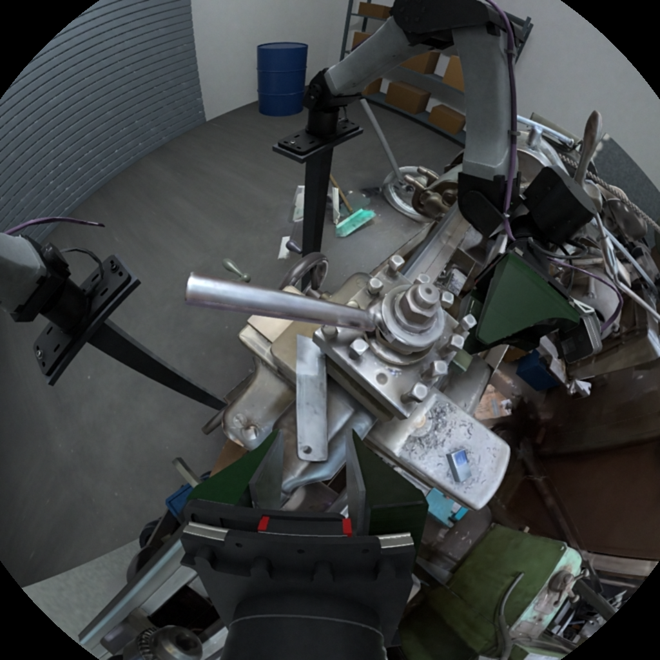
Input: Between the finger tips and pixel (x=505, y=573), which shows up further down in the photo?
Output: Pixel (x=505, y=573)
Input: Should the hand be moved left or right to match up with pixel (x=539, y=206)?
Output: Right
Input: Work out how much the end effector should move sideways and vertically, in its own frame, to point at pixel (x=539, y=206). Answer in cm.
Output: Right 22.9 cm, up 20.0 cm
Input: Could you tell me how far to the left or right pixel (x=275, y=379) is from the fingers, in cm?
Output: Left 4.6 cm
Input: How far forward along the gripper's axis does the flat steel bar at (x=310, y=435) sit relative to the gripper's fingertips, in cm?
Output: 2.1 cm
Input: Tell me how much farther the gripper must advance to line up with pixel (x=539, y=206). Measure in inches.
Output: 2.5 in
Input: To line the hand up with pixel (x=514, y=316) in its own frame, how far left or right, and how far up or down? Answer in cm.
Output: Right 15.6 cm, up 8.3 cm
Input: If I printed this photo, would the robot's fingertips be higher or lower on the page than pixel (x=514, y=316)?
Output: Lower
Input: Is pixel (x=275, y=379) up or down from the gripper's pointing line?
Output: Up
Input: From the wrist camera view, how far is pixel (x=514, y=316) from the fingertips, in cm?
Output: 18.0 cm
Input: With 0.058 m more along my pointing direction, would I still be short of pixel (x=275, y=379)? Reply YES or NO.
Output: YES
